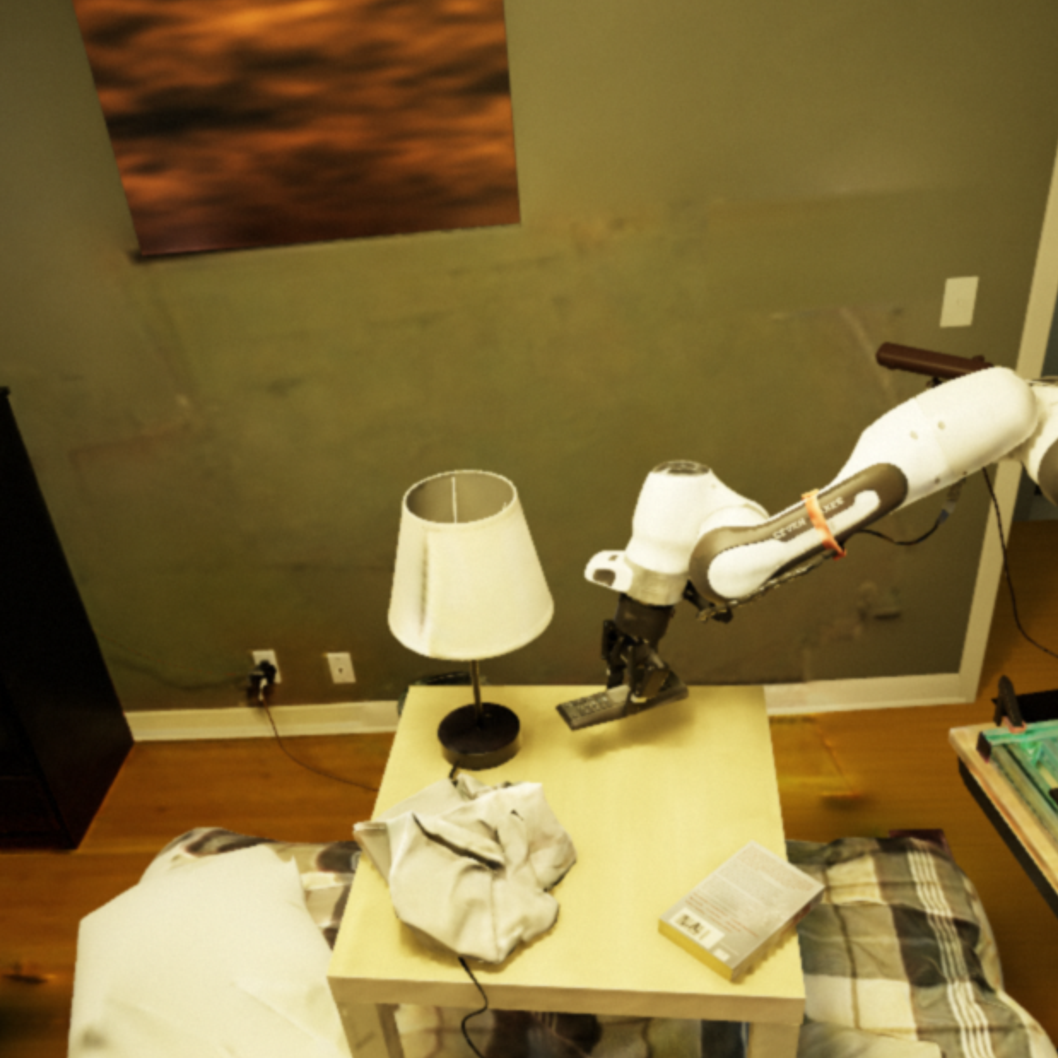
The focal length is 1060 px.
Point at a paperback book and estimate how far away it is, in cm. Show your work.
Position in the image: (720, 927)
Opposite edges: (709, 873), (774, 944)
Span in pixels = √((774 - 709)² + (944 - 873)²) = 96 px
Physical span ≈ 11.1 cm
Depth = focal length · physical span / span in pixels = 1060 · 11.1 / 96 = 122.6 cm
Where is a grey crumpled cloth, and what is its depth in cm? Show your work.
Position in the image: (508, 860)
Opposite edges: (395, 911), (559, 823)
Span in pixels = √((559 - 395)² + (911 - 823)²) = 186 px
Physical span ≈ 23.2 cm
Depth = focal length · physical span / span in pixels = 1060 · 23.2 / 186 = 132.2 cm
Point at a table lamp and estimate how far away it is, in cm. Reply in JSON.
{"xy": [462, 542], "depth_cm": 128.7}
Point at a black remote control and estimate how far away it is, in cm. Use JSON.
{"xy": [595, 711], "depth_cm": 146.5}
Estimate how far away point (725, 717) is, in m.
1.563
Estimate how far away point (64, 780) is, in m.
2.919
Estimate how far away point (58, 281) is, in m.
2.623
